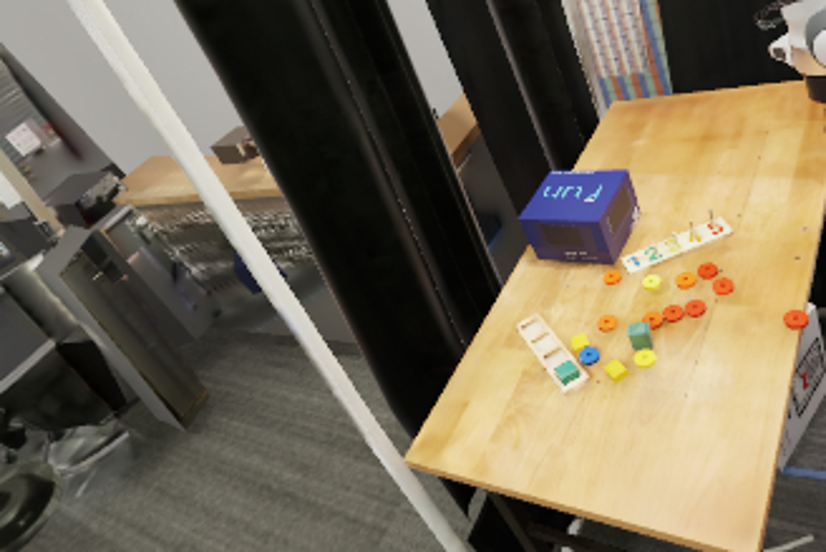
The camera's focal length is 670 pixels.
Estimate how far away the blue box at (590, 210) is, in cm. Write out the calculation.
Physical span ≈ 22.5 cm
Endpoints: (524, 210), (631, 210)
Span in the image = 631 − 524 = 107 px
Distance = focal length × physical span / span in the image = 670 × 22.5 / 107 = 140.9 cm
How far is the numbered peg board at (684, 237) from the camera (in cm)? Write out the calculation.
Physical span ≈ 21.7 cm
Endpoints: (623, 264), (725, 221)
Span in the image = √((725 − 623)² + (264 − 221)²) = 111 px
Distance = focal length × physical span / span in the image = 670 × 21.7 / 111 = 131.0 cm
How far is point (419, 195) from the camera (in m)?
1.433
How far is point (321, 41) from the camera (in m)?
1.102
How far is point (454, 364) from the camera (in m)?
1.453
